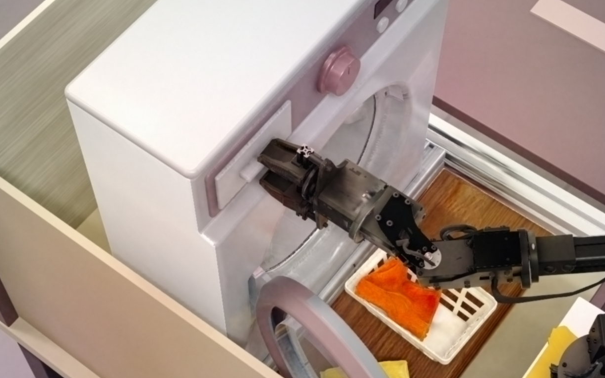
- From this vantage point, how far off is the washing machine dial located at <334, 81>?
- 3.3 feet.
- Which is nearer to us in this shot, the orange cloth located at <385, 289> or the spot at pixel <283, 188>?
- The spot at pixel <283, 188>.
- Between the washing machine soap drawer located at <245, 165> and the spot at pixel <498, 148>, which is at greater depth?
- The spot at pixel <498, 148>.
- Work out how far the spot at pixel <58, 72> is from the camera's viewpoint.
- 4.4 feet.
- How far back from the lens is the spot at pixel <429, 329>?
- 4.5 feet.
